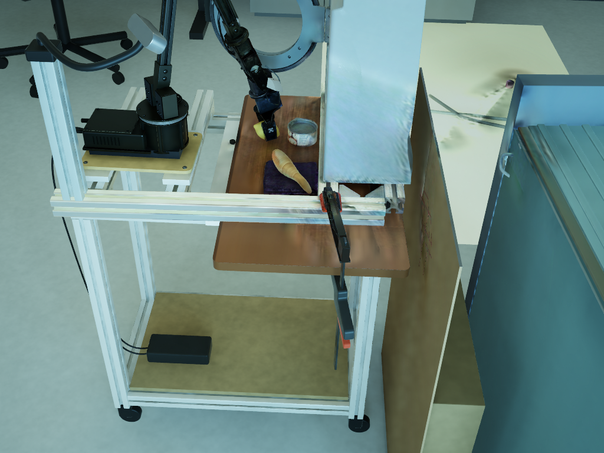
Prompt: What's the range from the camera to the washing machine seen at column 357, row 37, in m?
Response: Somewhere near 1.18 m.

Prompt: In this picture, how far from the camera is the surface at column 323, row 307, in m?
Response: Its depth is about 2.01 m.

Prompt: Which is at less depth: the surface at column 338, row 244 or the surface at column 103, row 120?
Response: It looks like the surface at column 338, row 244 is nearer.

Prompt: Pick the nearer of the beige tapered cylinder seen at column 284, row 165 and the surface at column 64, row 110.
Response: Should be the surface at column 64, row 110.

Prompt: What's the straight distance from the washing machine seen at column 357, row 37 over to the beige tapered cylinder seen at column 284, row 165, in m?
Response: approx 0.33 m

Prompt: In this photo, does the surface at column 415, row 125 lie less than 3 m from the point the shot was taken from?
Response: Yes.

